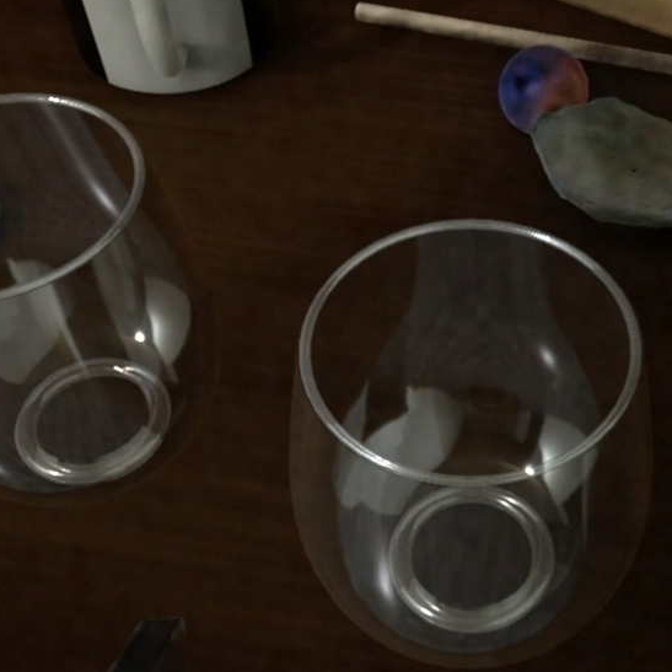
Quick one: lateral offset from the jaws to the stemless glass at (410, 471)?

left by 0.4 in

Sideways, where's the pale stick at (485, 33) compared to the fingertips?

right by 0.2 in

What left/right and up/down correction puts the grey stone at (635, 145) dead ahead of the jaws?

right by 2.0 in; up by 2.8 in

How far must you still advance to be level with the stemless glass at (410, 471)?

0.9 in

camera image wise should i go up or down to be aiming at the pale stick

up

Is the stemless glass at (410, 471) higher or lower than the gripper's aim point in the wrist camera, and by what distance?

up by 0.8 in

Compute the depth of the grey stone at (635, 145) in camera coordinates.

13.3 in

